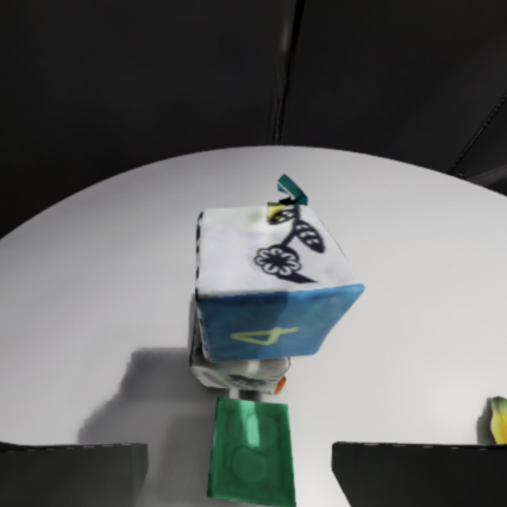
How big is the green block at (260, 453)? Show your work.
True size ≈ 5.4 cm
Edges: (211, 449), (292, 457)
Apparent size = sqrt((292 - 211)^2 + (457 - 449)^2) = 81 px
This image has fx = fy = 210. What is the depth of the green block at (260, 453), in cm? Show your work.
Distance = focal length * true size / apparent size = 210 * 5.4 / 81 = 14.0 cm
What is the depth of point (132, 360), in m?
0.241
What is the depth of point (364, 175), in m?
0.464
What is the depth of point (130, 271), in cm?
32.9
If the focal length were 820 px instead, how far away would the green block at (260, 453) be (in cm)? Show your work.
Distance = focal length * true size / apparent size = 820 * 5.4 / 81 = 54.7 cm
